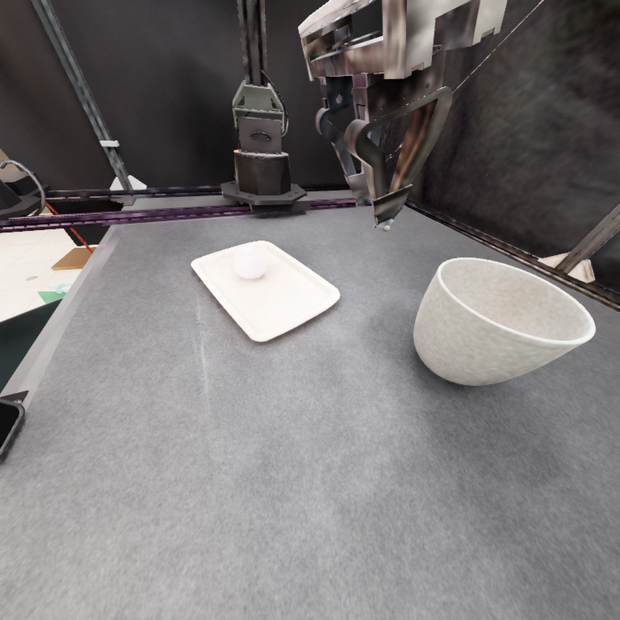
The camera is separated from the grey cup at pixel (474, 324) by 15 cm.
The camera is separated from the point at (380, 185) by 14 cm.
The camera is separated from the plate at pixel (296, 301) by 28 cm.
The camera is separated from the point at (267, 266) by 34 cm.
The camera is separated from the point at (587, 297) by 34 cm.
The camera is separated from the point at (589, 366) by 24 cm.
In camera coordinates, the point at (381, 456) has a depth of 16 cm.
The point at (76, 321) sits 24 cm from the camera.
